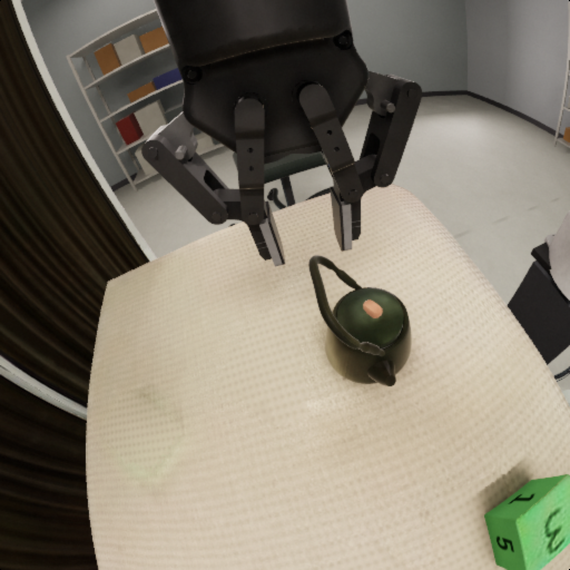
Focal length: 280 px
The image puts the dark green kettle at <354, 354> at a depth of 244 millimetres.
Between the spot at <167, 548> and the spot at <331, 277>, the object deeper in the scene is the spot at <331, 277>.
Measured from the camera, the spot at <505, 425> is 199 millimetres away.
Looking through the camera, the spot at <52, 273> is about 593 millimetres away.
In the real scene, the spot at <52, 273> and the dark green kettle at <354, 354> are separated by 809 millimetres, point to point.
Relative to the camera, the spot at <174, 281> is deeper than the spot at <220, 361> by 115 millimetres.
From the spot at <220, 361> to the spot at <167, 548> it is 247 millimetres.
